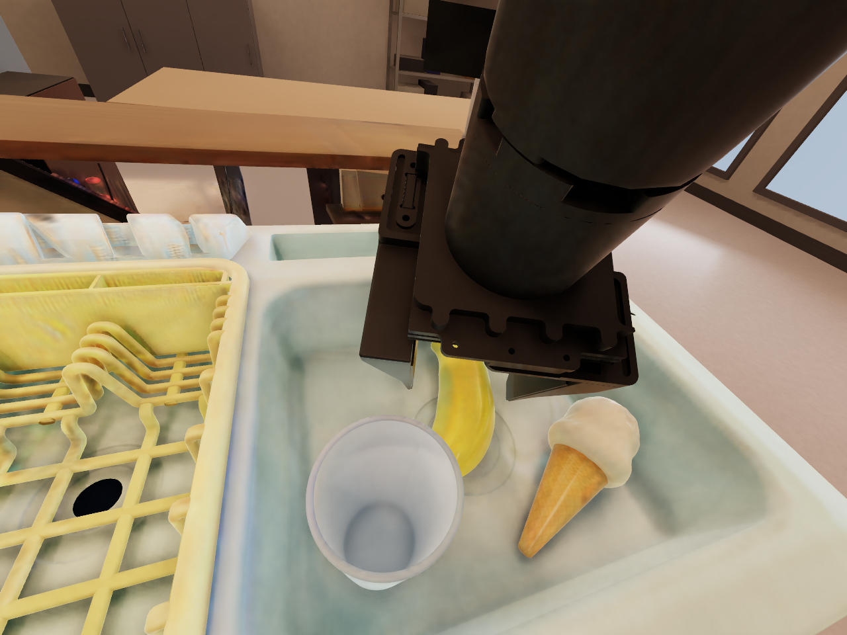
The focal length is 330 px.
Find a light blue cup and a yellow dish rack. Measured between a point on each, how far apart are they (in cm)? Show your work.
Light blue cup: pixel (368, 478), depth ≈ 14.5 cm
Yellow dish rack: pixel (89, 325), depth ≈ 16.2 cm
Offset across the image ≈ 15.5 cm
Depth offset = 16.2 − 14.5 = 1.7 cm
Distance = √(offset across the image² + depth offset²) = √(15.5² + 1.7²) = 15.6 cm
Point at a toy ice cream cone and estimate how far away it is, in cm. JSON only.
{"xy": [587, 465], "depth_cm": 16.0}
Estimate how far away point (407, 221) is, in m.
0.145
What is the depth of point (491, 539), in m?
0.159
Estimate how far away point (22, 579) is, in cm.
11.9
